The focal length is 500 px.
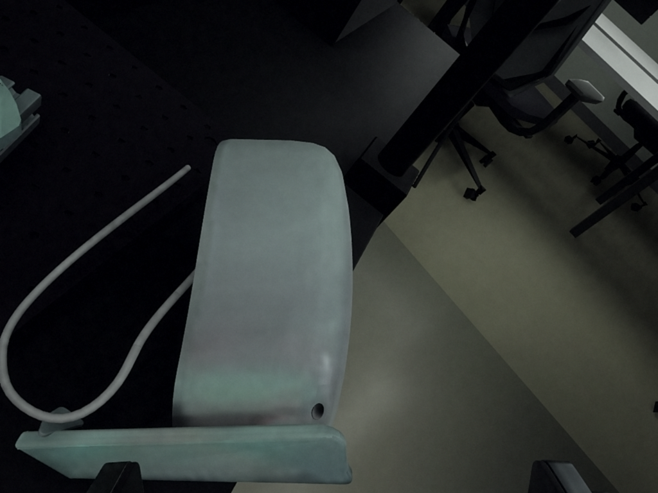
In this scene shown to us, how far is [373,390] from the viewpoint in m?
1.351

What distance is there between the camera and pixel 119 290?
0.990 feet

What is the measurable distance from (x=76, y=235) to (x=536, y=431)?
5.435ft

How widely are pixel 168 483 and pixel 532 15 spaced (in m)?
0.398

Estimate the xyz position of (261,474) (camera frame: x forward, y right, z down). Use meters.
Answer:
(0.202, -0.028, 0.093)

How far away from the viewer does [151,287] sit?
0.314 meters

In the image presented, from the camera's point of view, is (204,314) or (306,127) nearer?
(204,314)

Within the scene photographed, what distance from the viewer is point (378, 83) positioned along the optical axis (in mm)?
691

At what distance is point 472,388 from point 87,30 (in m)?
1.466

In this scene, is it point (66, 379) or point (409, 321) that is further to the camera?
point (409, 321)

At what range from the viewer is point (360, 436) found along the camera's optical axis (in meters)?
1.244

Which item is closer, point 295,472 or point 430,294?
point 295,472

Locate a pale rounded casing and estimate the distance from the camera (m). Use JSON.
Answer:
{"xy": [286, 328], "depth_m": 0.226}

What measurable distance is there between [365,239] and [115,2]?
32.5 centimetres

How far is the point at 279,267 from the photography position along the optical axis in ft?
0.798

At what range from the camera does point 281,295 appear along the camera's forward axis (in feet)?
0.772

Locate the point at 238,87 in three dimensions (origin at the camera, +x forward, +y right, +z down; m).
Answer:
(0.501, -0.092, -0.160)

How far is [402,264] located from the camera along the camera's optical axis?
176.0 cm
